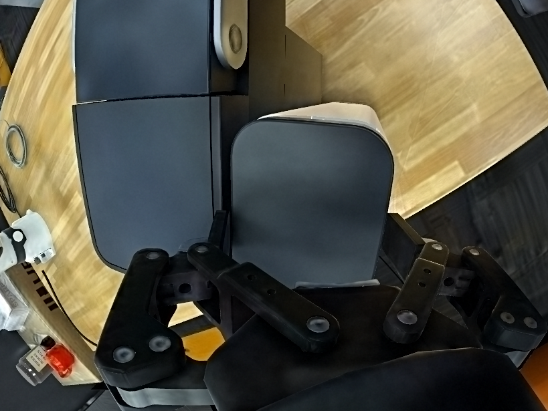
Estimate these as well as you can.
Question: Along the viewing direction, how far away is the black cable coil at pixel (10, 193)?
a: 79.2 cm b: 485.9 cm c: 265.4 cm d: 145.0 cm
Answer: a

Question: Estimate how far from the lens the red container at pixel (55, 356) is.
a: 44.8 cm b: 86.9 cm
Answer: b

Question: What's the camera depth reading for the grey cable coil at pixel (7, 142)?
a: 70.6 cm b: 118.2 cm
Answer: a

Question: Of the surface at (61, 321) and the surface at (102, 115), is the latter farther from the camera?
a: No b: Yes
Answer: a

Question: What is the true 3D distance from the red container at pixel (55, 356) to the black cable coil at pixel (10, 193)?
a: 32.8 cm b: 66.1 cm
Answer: b

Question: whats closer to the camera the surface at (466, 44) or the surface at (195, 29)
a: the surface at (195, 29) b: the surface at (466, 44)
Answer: a

